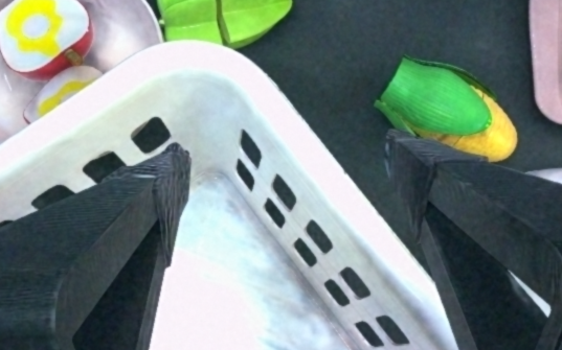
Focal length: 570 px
In this photo, of pixel <103, 335> and the toy apple at <34, 17>, the more distant one is the toy apple at <34, 17>.
Measured in 3D, the distance from the toy corn cob at <433, 107> to the toy apple at <34, 17> is 22.7cm.
The depth at pixel <52, 308> is 7.4cm.
The range from the camera to the toy corn cob at <433, 107> is 29.8cm.
Between pixel <542, 7> and pixel <27, 243>, the object deeper in the scene is pixel <542, 7>.
Along the camera's viewing axis, pixel <538, 245> is 8.3cm out.
